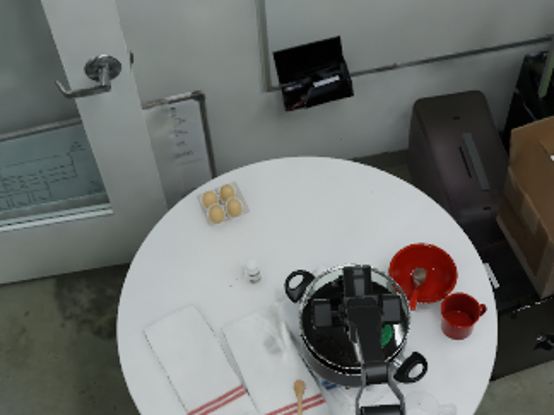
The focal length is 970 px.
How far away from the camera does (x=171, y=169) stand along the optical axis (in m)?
3.124

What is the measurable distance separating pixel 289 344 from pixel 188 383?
25.1cm

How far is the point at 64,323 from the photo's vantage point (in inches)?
122.96

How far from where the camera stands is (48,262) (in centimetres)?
315.1

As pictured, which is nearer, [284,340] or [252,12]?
[284,340]

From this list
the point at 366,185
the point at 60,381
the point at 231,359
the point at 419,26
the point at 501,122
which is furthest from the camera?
the point at 501,122

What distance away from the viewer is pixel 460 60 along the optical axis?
9.823ft

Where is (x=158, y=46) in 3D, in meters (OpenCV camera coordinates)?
(-0.332, -0.449, 2.691)

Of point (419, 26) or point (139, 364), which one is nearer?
point (139, 364)

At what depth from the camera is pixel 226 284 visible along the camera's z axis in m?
2.376

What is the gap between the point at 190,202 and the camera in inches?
98.84

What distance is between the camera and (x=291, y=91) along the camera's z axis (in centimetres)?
289.5

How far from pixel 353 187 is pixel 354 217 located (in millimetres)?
94

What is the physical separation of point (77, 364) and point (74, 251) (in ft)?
1.183

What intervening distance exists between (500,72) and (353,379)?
135.0 cm

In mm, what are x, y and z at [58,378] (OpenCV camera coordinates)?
(-679, 533, 3020)

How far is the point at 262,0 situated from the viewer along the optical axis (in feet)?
8.524

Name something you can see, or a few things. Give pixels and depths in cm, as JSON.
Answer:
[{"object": "red mug", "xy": [455, 304], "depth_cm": 228.7}, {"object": "red striped towel", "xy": [253, 342], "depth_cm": 228.2}, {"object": "red bowl", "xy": [431, 287], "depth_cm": 234.4}]
